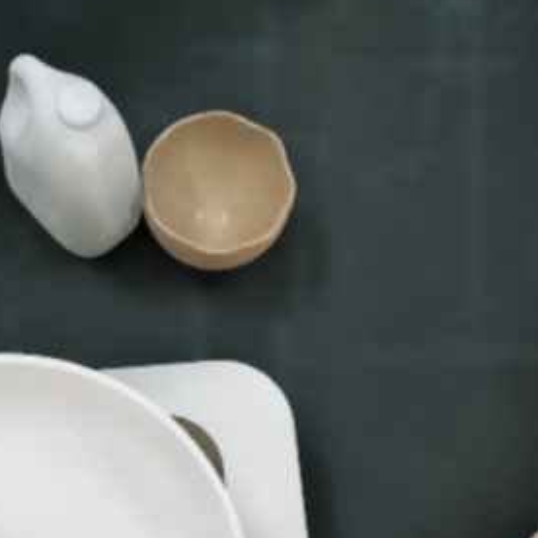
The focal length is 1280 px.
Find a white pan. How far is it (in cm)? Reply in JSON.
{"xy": [4, 455], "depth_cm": 32.2}
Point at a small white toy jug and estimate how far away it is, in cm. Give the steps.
Position in the image: (76, 199)
Endpoints: (7, 87), (134, 228)
Apparent size = √((134 - 7)² + (228 - 87)²) = 190 px
Actual size ≈ 5.1 cm
Depth = focal length × actual size / apparent size = 1280 × 5.1 / 190 = 34.4 cm
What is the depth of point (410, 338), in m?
0.374
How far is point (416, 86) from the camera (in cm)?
39.3
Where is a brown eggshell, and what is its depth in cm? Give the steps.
Position in the image: (213, 207)
Endpoints: (192, 117), (241, 264)
Apparent size = √((241 - 192)² + (264 - 117)²) = 155 px
Actual size ≈ 4.3 cm
Depth = focal length × actual size / apparent size = 1280 × 4.3 / 155 = 35.5 cm
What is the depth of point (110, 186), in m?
0.335
